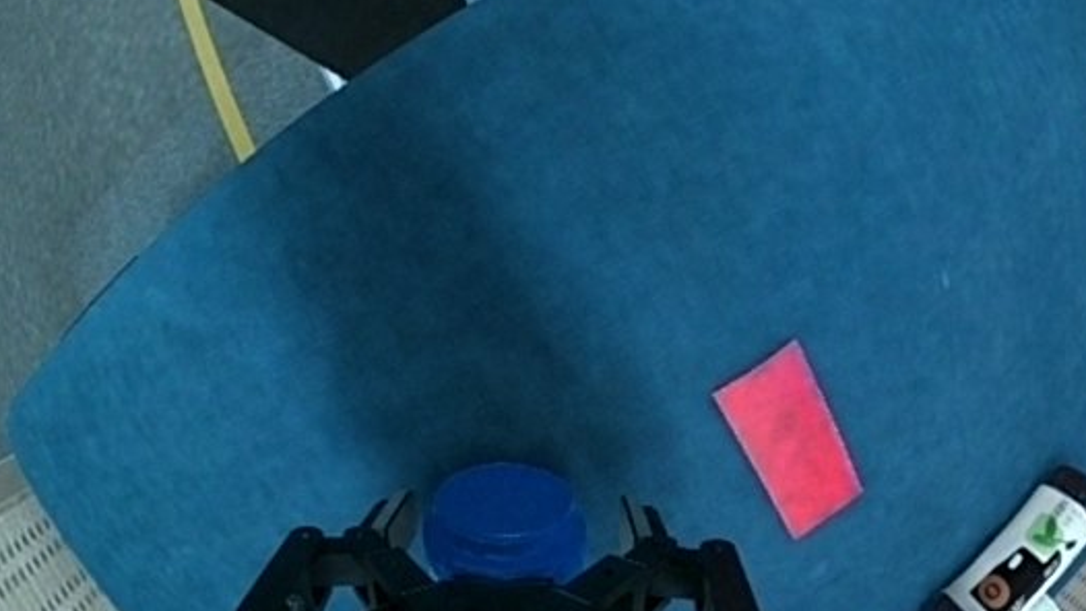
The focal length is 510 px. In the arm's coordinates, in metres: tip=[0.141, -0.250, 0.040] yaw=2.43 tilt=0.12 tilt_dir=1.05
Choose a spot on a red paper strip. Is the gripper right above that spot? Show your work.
Red paper strip: at (791, 461)
Going straight down, the gripper lands at: (518, 486)
Error right in the image ≈ 0.132 m
Error up in the image ≈ 0.003 m
Image right, in the arm's axes = (cos(yaw), sin(yaw)) = (cos(2.43), sin(2.43)) = (-0.757, 0.653)
Image up, in the arm's axes = (-sin(yaw), cos(yaw)) = (-0.653, -0.757)
Move = error right × image right + error up × image up = 0.132 × (-0.757, 0.653) + 0.003 × (-0.653, -0.757) = (-0.102, 0.084) m
Target = tip + move = (0.141, -0.250) + (-0.102, 0.084) = (0.039, -0.166) m
Length of the move = √((-0.102)² + 0.084²) = 0.132 m
Lined up (within 0.02 m)? 0.132 ≥ 0.02, so no
